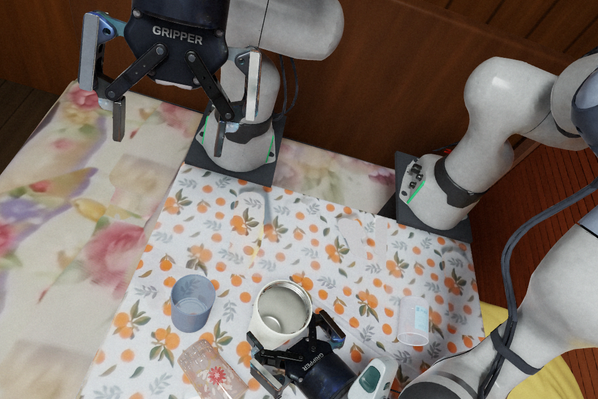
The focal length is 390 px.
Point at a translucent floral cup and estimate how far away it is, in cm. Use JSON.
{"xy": [213, 391], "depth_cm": 56.8}
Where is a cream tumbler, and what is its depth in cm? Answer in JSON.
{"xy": [290, 307], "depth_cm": 65.4}
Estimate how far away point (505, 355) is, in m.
0.482
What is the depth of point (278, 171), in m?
1.249
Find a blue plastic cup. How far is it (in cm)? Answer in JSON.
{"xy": [185, 308], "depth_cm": 67.7}
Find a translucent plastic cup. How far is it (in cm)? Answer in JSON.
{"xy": [413, 312], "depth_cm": 73.8}
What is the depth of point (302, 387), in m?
0.546
